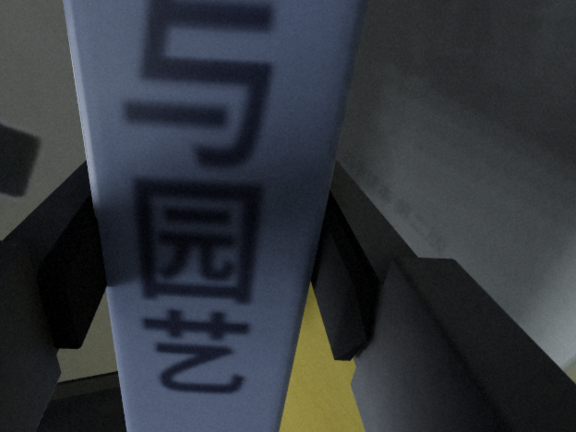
How far apart are the spot at (236, 222) and the lilac grey book at pixel (206, 129) in real space, point to point?
It comes to 1.4 cm.

Check whether the distance from the camera to the lilac grey book at pixel (206, 129) exceeds 7 cm. True or false?
False.

Compute the depth of the spot at (471, 29) in camera coordinates.
13.8 cm or so.

Give me the depth of the spot at (214, 358).
6.3 cm.

How far is the spot at (236, 222) from me, looking through this camera?
Around 4.9 cm.

From the camera, how far is the spot at (523, 16)?
12.3 cm, roughly.

